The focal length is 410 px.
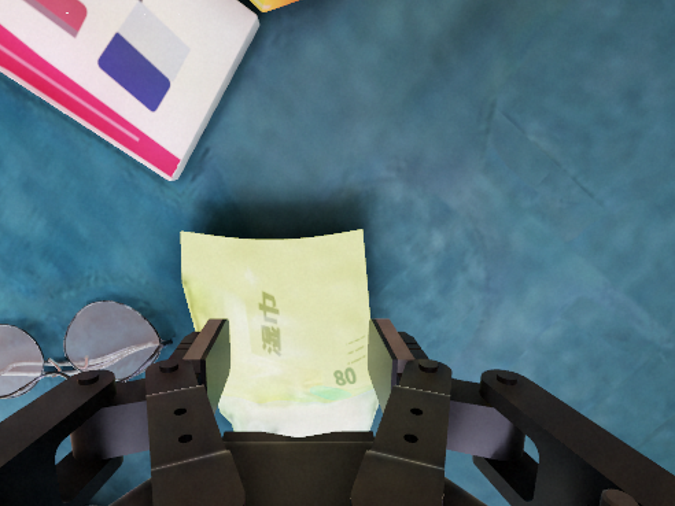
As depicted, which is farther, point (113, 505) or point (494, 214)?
point (494, 214)

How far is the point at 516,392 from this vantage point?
101 mm

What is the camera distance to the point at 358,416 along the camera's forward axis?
26.8 cm

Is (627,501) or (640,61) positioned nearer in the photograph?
(627,501)

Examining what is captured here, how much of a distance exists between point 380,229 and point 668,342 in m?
0.207

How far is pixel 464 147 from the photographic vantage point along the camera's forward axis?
0.235 meters

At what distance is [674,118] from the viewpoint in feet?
0.789

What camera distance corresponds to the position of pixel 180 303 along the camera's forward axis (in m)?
0.249

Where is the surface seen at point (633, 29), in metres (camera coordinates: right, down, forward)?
(0.146, -0.111, 0.224)

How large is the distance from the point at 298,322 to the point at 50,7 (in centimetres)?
19.1

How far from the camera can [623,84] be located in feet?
0.761

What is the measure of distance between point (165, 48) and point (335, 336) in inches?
6.63

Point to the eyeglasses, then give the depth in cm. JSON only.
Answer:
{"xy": [99, 336], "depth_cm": 24.0}

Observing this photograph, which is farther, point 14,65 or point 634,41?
point 634,41

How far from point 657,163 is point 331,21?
19.6cm

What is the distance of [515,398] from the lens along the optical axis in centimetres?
9.9

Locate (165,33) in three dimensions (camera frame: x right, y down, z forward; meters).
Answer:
(-0.081, -0.102, 0.190)

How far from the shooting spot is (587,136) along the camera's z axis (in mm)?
239
